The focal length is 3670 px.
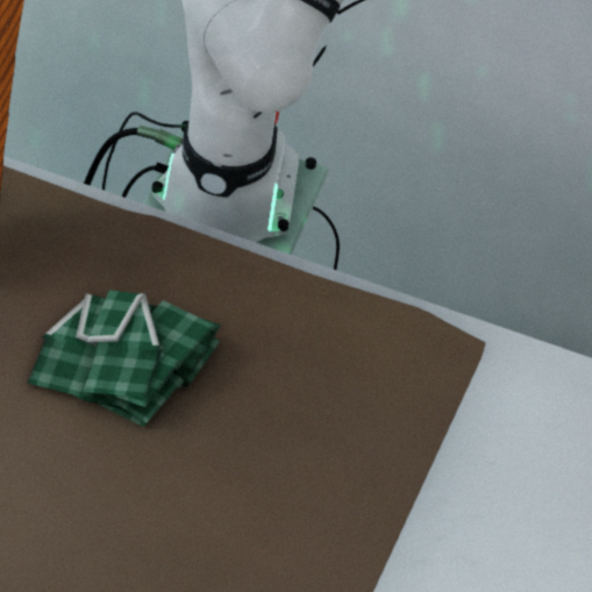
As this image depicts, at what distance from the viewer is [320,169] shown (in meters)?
4.962

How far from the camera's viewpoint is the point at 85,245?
4639 mm

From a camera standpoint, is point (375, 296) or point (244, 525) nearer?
point (244, 525)

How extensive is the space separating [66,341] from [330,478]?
374 mm

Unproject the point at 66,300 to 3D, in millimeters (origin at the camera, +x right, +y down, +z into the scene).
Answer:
(-285, 6, 4571)

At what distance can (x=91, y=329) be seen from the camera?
177.79 inches

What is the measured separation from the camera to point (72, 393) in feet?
14.617

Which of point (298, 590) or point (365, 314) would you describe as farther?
point (365, 314)

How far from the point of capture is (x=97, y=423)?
4.435 metres

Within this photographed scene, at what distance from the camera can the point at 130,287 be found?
459.8 centimetres

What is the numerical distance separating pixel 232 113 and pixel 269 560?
25.64 inches

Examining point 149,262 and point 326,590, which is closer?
point 326,590

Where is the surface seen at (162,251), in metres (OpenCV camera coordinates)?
(-0.169, -0.056, 4.647)

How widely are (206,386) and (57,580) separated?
362mm

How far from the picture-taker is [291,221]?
4.887m

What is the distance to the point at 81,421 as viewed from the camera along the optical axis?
174.61 inches

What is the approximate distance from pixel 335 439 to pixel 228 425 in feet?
0.430
